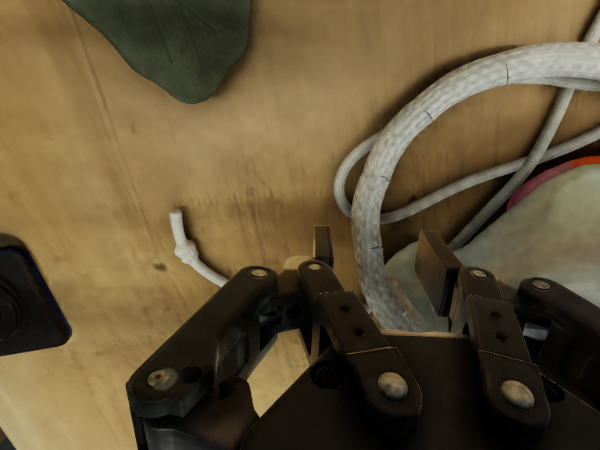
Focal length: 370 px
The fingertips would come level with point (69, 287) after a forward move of 2.1 centimeters.
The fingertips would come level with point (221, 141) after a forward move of 2.3 centimeters.
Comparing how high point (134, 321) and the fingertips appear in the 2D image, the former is lower.
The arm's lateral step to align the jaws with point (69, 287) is 16.8 centimeters left.
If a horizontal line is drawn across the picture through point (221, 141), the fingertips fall below it.
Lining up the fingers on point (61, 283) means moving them 17.2 centimeters left and 3.7 centimeters down.
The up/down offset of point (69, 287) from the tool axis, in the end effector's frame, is 3.9 centimeters down.
